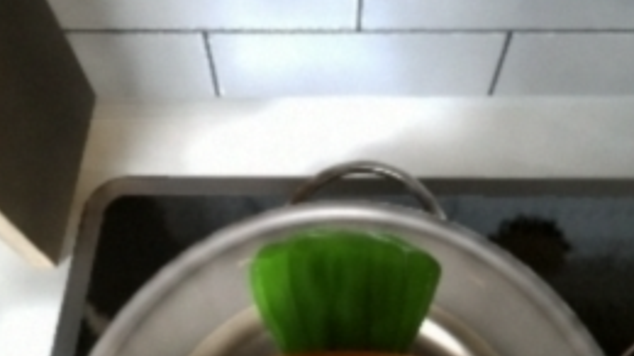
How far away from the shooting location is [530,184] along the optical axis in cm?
23.0

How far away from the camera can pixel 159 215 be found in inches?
9.01

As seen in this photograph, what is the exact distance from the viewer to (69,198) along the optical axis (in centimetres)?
23.2

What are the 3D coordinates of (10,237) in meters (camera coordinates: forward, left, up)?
(0.201, 0.087, -0.016)

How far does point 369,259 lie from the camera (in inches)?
3.98

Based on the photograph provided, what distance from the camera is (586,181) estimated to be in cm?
23.0

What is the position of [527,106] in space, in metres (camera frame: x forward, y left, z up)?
(0.249, -0.077, 0.027)

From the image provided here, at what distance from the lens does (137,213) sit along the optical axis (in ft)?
0.753

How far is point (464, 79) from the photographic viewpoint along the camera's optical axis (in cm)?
24.2

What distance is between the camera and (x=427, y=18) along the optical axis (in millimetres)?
214

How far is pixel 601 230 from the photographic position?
0.222 m
